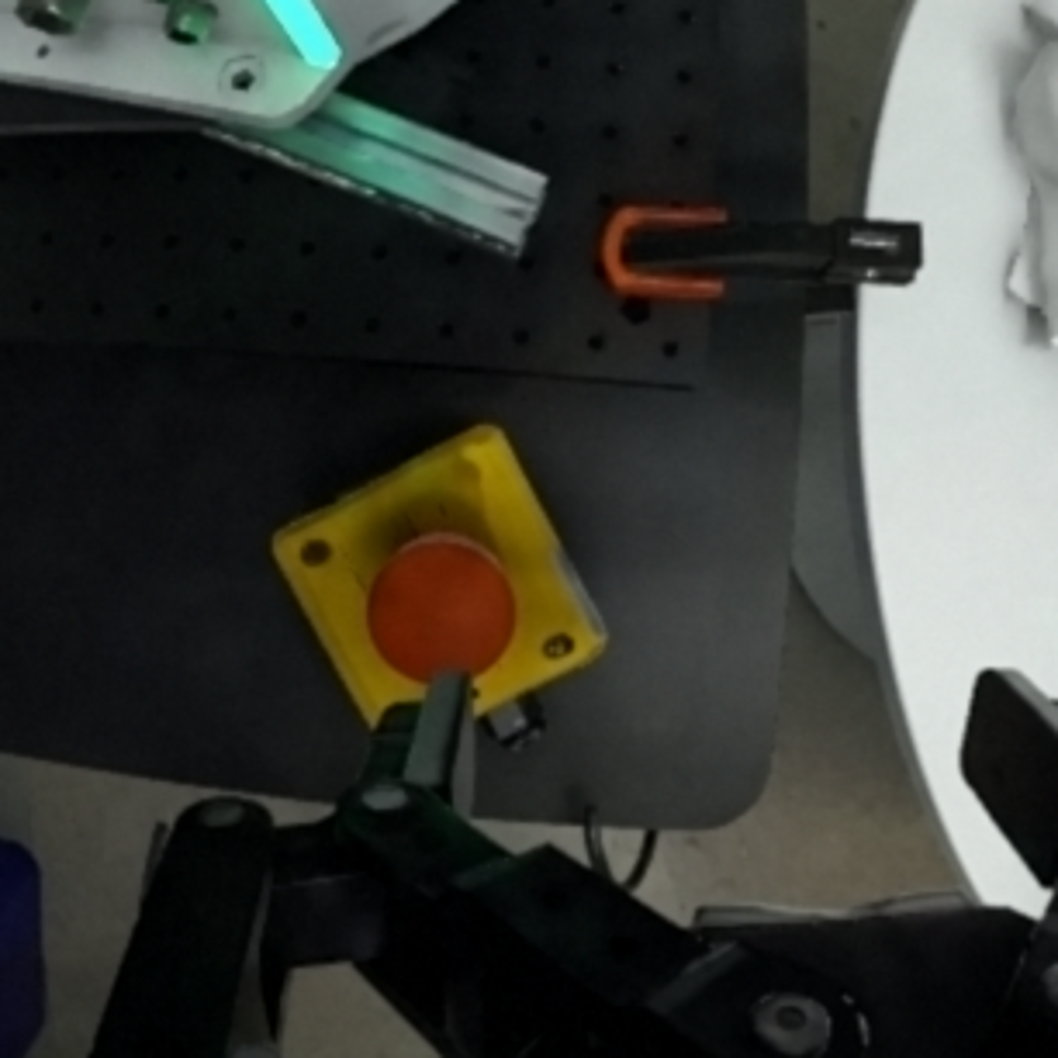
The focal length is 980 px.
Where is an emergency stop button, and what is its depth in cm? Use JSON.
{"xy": [406, 596], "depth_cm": 23.1}
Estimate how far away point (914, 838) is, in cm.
111.9
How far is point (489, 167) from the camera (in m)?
0.302
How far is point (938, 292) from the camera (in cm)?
42.4
